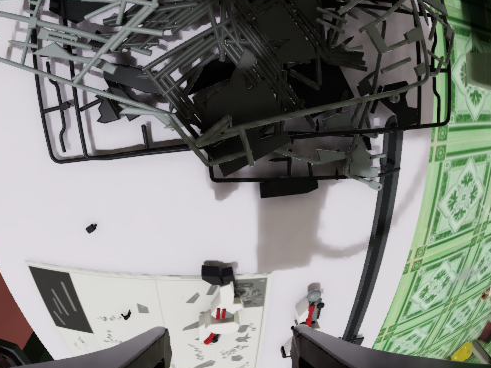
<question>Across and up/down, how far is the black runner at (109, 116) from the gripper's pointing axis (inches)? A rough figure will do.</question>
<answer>3 in to the left, 4 in up</answer>
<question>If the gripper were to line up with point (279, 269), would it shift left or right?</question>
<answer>Right</answer>
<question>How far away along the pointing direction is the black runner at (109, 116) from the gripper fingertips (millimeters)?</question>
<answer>About 63 mm</answer>
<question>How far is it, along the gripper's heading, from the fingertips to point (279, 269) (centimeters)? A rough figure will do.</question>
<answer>About 11 cm</answer>
